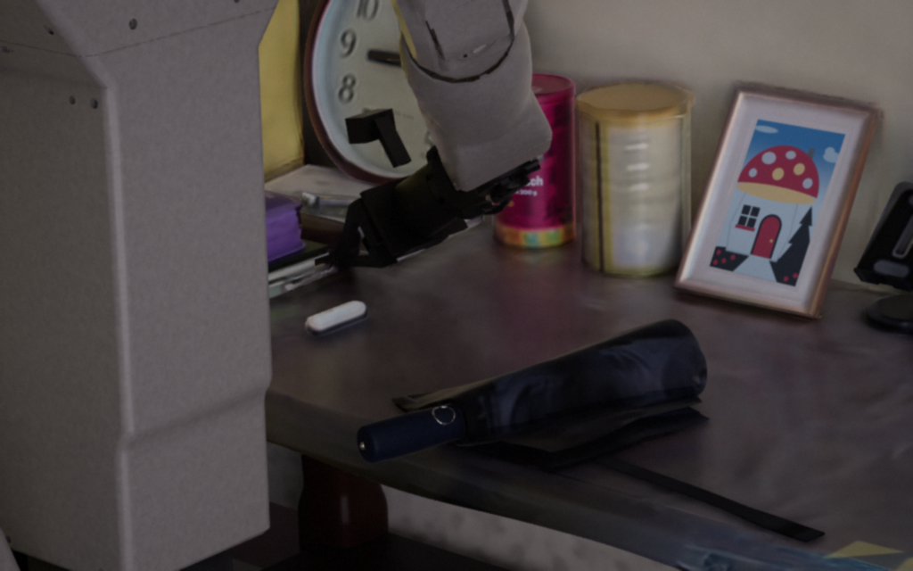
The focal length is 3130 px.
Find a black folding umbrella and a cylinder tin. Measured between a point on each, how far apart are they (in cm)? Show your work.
Black folding umbrella: at (522, 409), depth ≈ 249.3 cm
Cylinder tin: at (655, 217), depth ≈ 292.4 cm
Gap across the image ≈ 21.0 cm
Depth gap = 292.4 - 249.3 = 43.1 cm
Straight-line distance = sqrt(gap across the image^2 + depth gap^2) = sqrt(21.0^2 + 43.1^2) = 47.9 cm
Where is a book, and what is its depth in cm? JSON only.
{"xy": [273, 278], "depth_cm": 287.1}
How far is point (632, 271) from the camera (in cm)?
293.7
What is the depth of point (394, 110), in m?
3.14
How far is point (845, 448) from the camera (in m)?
2.50
